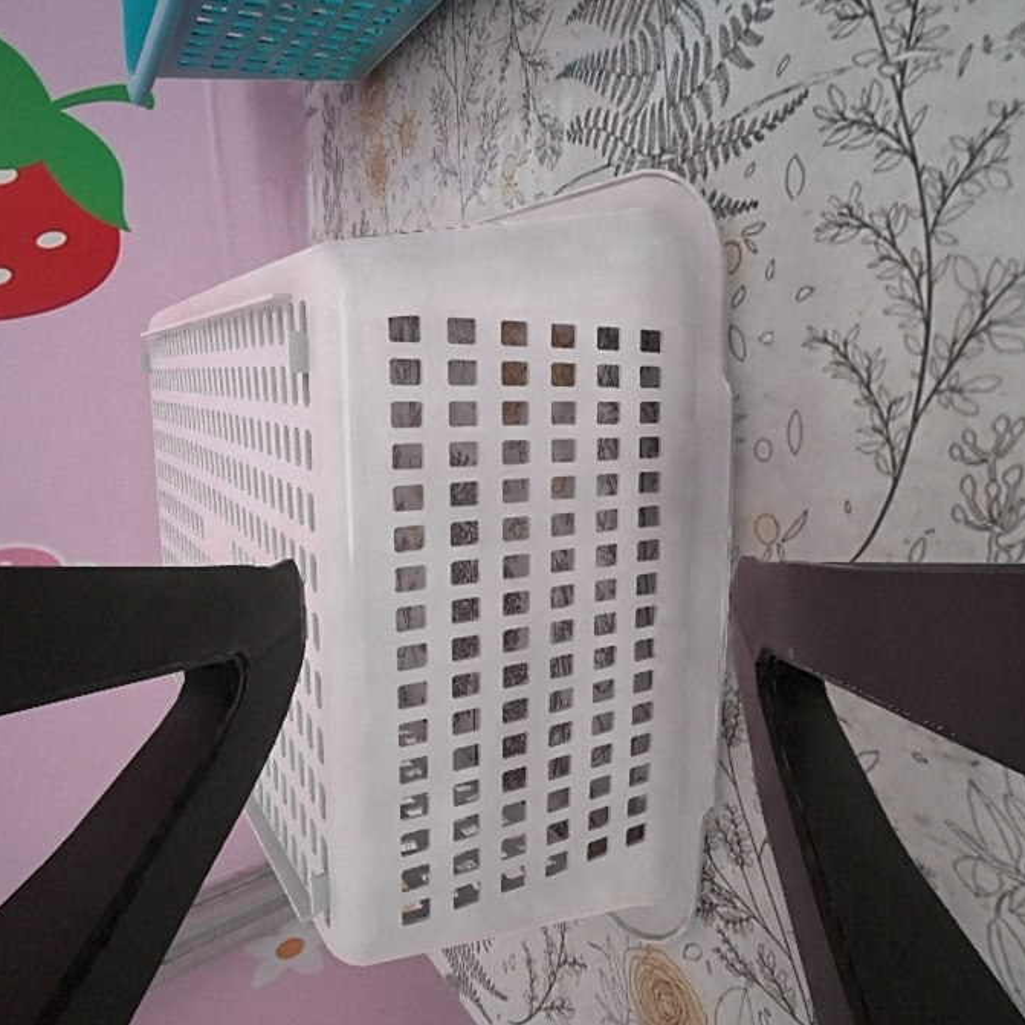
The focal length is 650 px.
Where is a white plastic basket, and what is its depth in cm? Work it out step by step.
Location: (266, 485)
Opposite edges: (423, 229), (505, 934)
Size in pixels = √((505 − 423)² + (934 − 229)²) = 710 px
Actual size ≈ 19.8 cm
Distance = focal length × actual size ÷ size in pixels = 650 × 19.8 ÷ 710 = 18.1 cm
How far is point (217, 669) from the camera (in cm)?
7.2
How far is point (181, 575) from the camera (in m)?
0.061
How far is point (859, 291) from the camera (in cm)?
16.0
